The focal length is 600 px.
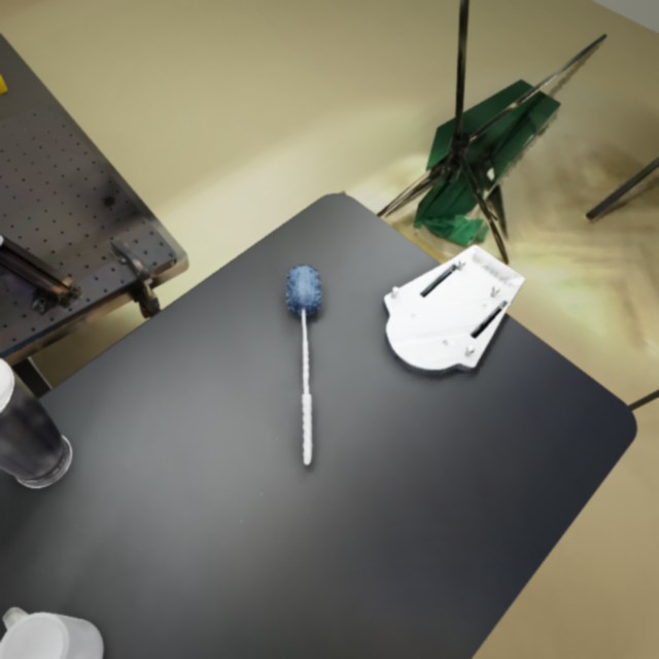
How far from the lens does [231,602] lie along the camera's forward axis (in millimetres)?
781

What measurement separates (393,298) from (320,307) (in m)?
0.126

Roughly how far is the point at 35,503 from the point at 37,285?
0.328 metres

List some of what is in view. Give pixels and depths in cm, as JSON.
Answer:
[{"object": "bottle brush", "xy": [301, 289], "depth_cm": 98.6}, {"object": "metal plate", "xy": [472, 292], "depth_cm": 103.7}]

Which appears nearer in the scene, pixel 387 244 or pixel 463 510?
pixel 463 510

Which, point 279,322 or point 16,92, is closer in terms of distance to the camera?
point 279,322

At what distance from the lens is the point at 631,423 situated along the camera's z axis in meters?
0.950

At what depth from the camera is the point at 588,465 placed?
0.909m

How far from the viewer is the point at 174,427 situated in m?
0.900

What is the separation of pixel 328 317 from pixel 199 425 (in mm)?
280

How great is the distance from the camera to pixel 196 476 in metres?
0.864

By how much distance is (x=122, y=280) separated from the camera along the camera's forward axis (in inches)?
38.74

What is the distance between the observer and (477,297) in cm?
103.3

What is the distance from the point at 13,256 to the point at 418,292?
666 millimetres

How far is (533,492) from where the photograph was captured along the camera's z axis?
2.894 ft

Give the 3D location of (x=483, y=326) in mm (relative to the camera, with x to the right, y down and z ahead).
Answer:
(264, -4, 1028)

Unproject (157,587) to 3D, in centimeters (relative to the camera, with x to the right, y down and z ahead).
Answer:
(-22.6, 33.8, 78.5)

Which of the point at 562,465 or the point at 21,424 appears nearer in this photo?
the point at 21,424
